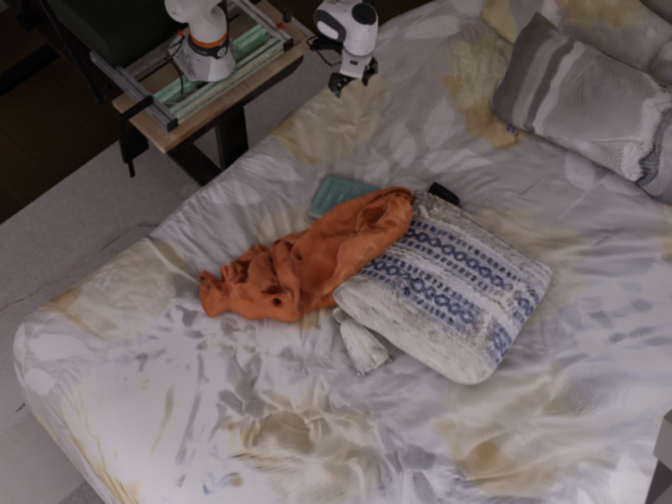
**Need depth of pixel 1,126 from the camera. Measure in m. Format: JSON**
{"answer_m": 5.70}

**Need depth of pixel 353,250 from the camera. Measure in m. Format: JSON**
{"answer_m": 4.48}

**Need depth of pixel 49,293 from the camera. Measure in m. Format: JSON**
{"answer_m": 5.31}

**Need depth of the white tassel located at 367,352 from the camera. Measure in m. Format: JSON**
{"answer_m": 4.39}

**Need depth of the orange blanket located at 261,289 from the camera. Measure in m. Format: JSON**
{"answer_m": 4.43}

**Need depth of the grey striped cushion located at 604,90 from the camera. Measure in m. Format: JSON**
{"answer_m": 4.66}

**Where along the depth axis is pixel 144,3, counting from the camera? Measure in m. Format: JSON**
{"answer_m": 4.85}

